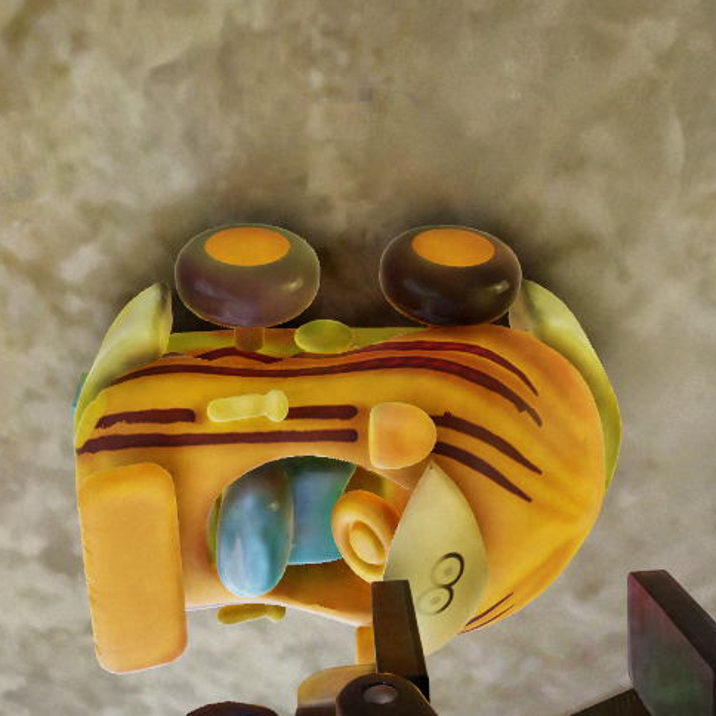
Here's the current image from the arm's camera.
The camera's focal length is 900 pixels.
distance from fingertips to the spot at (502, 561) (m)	0.02
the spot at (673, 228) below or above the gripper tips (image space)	above
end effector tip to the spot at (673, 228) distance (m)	0.10
